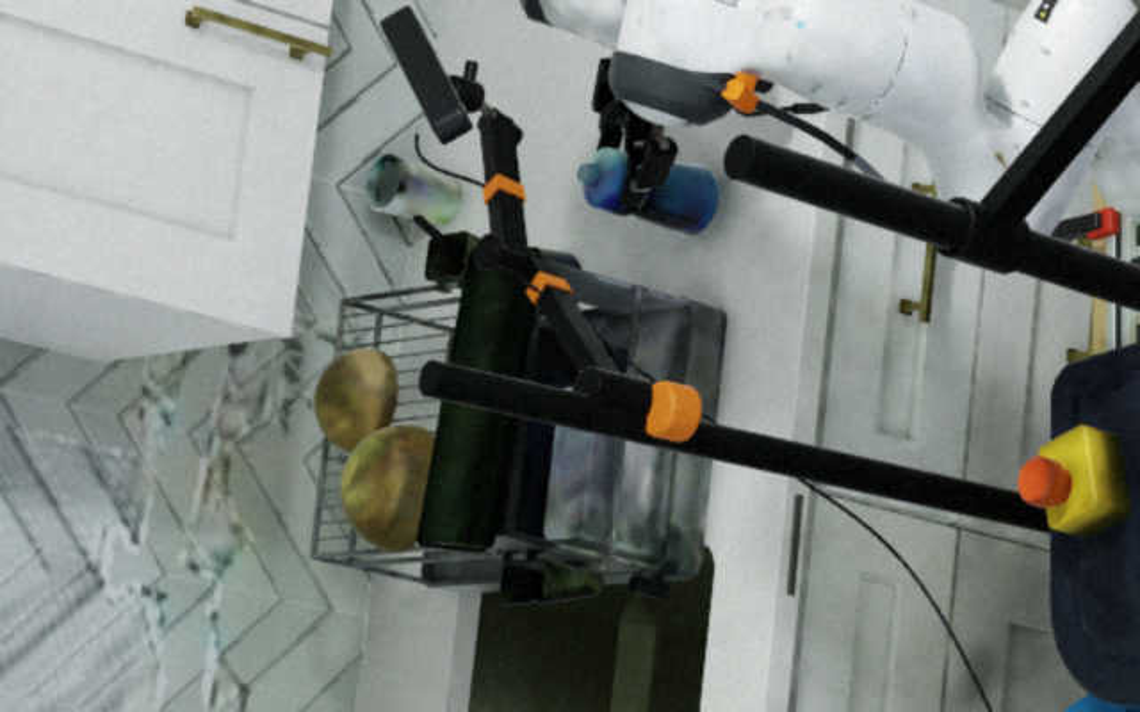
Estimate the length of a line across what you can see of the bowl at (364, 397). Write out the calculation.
Actual size ≈ 9.6 cm
Edge pixels: (317, 423), (395, 370)
Apparent size = √((395 − 317)² + (423 − 370)²) = 94 px
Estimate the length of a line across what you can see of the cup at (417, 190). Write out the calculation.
Actual size ≈ 10.2 cm
Edge pixels: (367, 179), (461, 200)
Apparent size = √((461 − 367)² + (200 − 179)²) = 96 px
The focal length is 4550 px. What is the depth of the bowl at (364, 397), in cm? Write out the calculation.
Distance = focal length × actual size ÷ apparent size = 4550 × 9.6 ÷ 94 = 464.7 cm
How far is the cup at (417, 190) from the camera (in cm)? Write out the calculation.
Distance = focal length × actual size ÷ apparent size = 4550 × 10.2 ÷ 96 = 483.4 cm
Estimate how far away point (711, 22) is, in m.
3.77
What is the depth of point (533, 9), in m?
4.20
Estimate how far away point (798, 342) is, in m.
4.38
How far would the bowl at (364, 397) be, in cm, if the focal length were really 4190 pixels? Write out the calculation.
Distance = focal length × actual size ÷ apparent size = 4190 × 9.6 ÷ 94 = 427.9 cm
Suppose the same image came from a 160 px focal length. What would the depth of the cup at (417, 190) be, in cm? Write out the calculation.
Distance = focal length × actual size ÷ apparent size = 160 × 10.2 ÷ 96 = 17.0 cm
